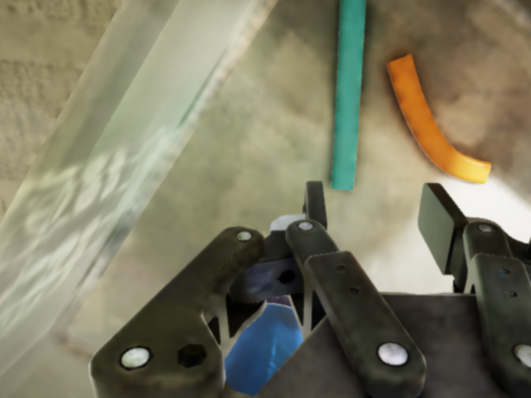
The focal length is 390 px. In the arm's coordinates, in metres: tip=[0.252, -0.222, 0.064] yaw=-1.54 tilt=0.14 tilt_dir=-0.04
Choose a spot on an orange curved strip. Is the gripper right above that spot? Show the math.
Orange curved strip: pixel (401, 85)
Spot straight below the gripper: (345, 156)
Error right in the picture ~ 0.034 m
Error up in the picture ~ 0.048 m
Picture right, in the arm's axes = (cos(yaw), sin(yaw)) = (cos(-1.54), sin(-1.54)) = (0.031, -1.000)
Picture up, in the arm's axes = (-sin(yaw), cos(yaw)) = (1.000, 0.031)
Move = error right * picture right + error up * picture up = 0.034 * (0.031, -1.000) + 0.048 * (1.000, 0.031) = (0.049, -0.033) m
Target = tip + move = (0.252, -0.222) + (0.049, -0.033) = (0.301, -0.255) m
Distance to move = sqrt(0.049**2 + (-0.033)**2) = 0.059 m
Lined up (within 0.02 m)? 0.059 >= 0.02, so no
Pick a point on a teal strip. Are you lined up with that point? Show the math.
Teal strip: pixel (352, 15)
Spot straight below the gripper: (345, 156)
Error right in the picture ~ 0.001 m
Error up in the picture ~ 0.088 m
Picture right, in the arm's axes = (cos(yaw), sin(yaw)) = (cos(-1.54), sin(-1.54)) = (0.031, -1.000)
Picture up, in the arm's axes = (-sin(yaw), cos(yaw)) = (1.000, 0.031)
Move = error right * picture right + error up * picture up = 0.001 * (0.031, -1.000) + 0.088 * (1.000, 0.031) = (0.088, 0.002) m
Target = tip + move = (0.252, -0.222) + (0.088, 0.002) = (0.340, -0.220) m
Distance to move = sqrt(0.088**2 + 0.002**2) = 0.088 m
Lined up (within 0.02 m)? 0.088 >= 0.02, so no
